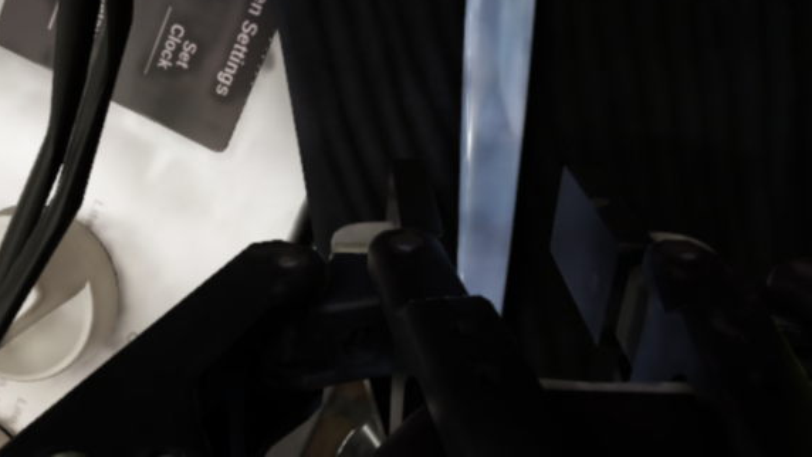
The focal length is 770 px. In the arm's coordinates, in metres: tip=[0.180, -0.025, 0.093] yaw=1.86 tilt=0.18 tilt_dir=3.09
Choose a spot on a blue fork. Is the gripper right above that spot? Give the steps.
Blue fork: at (506, 4)
Spot straight below the gripper: (473, 186)
Gap right in the image ≈ 0.004 m
Gap up in the image ≈ 0.042 m
Image right, in the arm's axes = (cos(yaw), sin(yaw)) = (cos(1.86), sin(1.86)) = (-0.285, 0.958)
Image up, in the arm's axes = (-sin(yaw), cos(yaw)) = (-0.958, -0.285)
Move = gap right × image right + gap up × image up = 0.004 × (-0.285, 0.958) + 0.042 × (-0.958, -0.285) = (-0.041, -0.008) m
Goal = tip + move = (0.180, -0.025) + (-0.041, -0.008) = (0.139, -0.033) m
Length of the move = √((-0.041)² + (-0.008)²) = 0.042 m
Lined up (within 0.02 m)? 0.042 ≥ 0.02, so no
